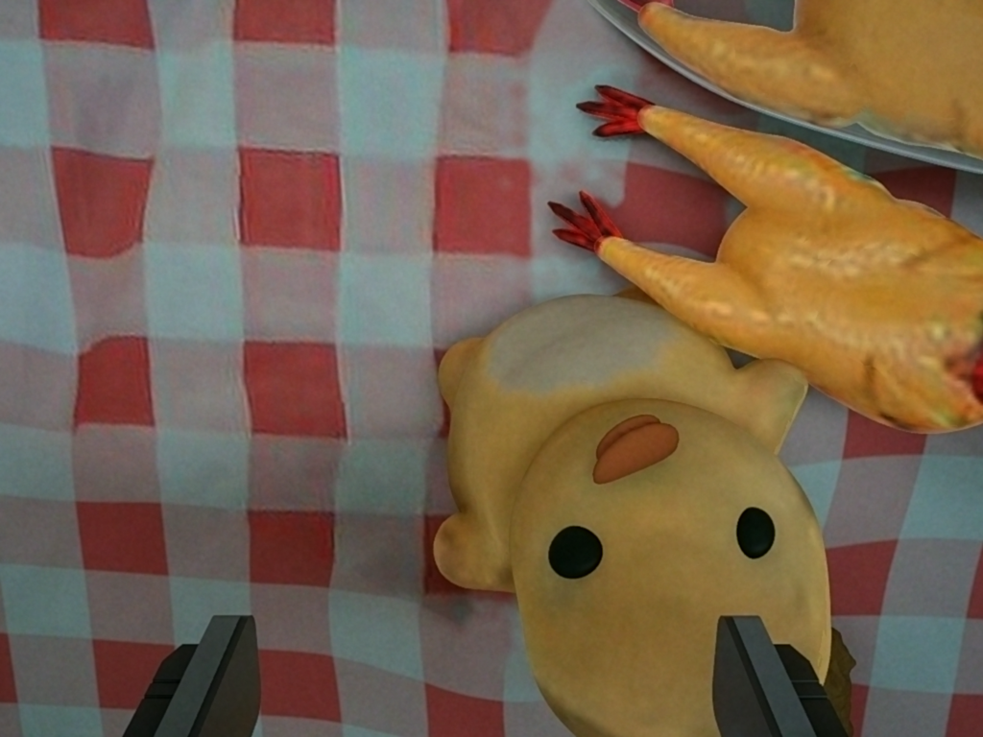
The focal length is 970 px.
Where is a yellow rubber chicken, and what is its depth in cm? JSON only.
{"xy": [903, 351], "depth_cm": 30.9}
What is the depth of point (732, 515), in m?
0.261
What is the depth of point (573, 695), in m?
0.257
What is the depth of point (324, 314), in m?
0.419
